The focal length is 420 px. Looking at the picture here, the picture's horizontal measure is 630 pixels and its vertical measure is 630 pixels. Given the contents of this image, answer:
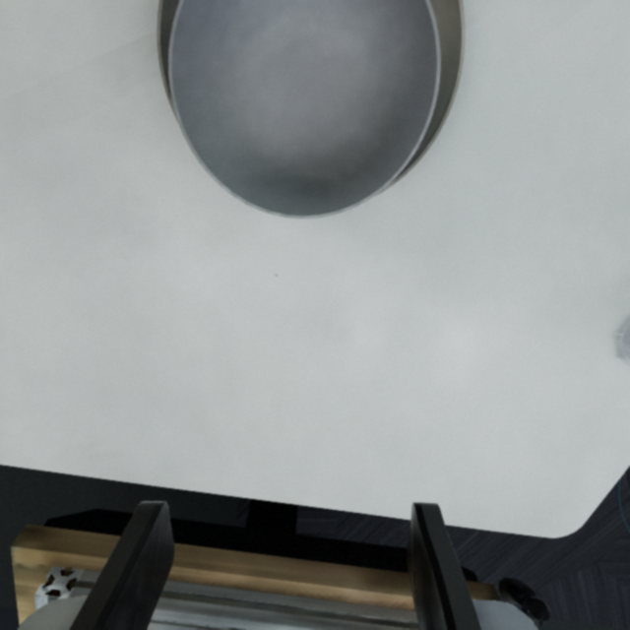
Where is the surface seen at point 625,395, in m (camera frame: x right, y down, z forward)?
(0.337, 0.087, 0.457)

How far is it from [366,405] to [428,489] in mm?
141

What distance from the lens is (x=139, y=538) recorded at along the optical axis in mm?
101

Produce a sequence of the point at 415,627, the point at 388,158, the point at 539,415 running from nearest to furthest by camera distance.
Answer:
1. the point at 388,158
2. the point at 539,415
3. the point at 415,627

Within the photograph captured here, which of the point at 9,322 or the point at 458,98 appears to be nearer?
the point at 458,98

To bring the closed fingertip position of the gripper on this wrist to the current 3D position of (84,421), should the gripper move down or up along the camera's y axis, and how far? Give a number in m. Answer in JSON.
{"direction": "down", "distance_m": 0.064}

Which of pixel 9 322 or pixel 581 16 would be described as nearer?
pixel 581 16

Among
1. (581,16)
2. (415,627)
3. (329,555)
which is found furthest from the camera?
(329,555)

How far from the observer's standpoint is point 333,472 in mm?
496

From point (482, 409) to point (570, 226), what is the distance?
20.7cm

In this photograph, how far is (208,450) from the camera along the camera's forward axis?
1.595ft

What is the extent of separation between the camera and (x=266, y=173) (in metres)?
0.334

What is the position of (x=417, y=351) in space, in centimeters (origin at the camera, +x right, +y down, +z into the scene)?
(10.8, 3.9, 44.1)

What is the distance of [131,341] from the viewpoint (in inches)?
17.30

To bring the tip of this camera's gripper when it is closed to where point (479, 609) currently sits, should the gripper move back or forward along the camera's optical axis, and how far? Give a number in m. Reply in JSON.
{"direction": "back", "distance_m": 0.036}

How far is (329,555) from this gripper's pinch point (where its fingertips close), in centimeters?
53.1

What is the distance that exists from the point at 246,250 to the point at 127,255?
116mm

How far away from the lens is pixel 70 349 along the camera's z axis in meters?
0.444

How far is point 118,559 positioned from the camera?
0.313 feet

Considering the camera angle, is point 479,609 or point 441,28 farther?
point 441,28

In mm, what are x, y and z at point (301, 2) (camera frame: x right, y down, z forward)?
(-9, -222, 299)

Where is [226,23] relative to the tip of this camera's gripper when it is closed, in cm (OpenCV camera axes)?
(-5.4, -25.9, 16.9)

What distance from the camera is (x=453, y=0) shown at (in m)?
0.293

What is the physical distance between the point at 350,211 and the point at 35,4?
0.305m

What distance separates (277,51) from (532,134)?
228 millimetres

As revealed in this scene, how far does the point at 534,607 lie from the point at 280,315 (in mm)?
461

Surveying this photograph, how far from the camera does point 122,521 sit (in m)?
0.575
